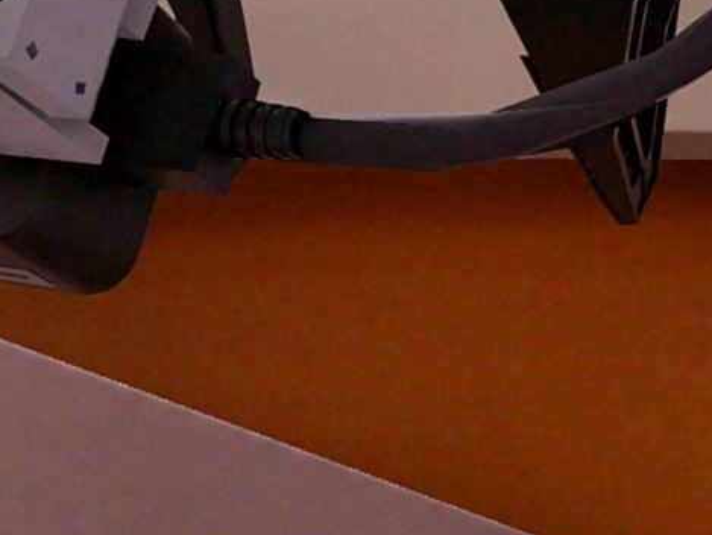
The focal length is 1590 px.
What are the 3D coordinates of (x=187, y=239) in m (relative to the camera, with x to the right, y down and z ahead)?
(-0.050, -0.008, 0.468)

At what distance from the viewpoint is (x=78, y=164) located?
0.206 metres

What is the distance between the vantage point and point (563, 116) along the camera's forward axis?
0.179 metres

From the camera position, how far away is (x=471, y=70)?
0.464 m

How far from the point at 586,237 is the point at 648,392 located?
0.058m

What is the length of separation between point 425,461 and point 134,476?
8.7 centimetres

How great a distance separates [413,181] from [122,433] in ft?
0.494

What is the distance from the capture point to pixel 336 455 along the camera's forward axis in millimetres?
411

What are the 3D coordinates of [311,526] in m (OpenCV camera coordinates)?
(-0.010, 0.056, 0.342)

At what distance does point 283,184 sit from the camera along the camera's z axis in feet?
1.578

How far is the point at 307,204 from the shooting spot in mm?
474

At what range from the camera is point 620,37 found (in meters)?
0.228

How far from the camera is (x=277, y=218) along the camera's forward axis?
1.547 feet

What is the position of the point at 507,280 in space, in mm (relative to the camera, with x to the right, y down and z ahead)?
(43, 4, 448)

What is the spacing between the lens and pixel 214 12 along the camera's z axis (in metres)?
0.322
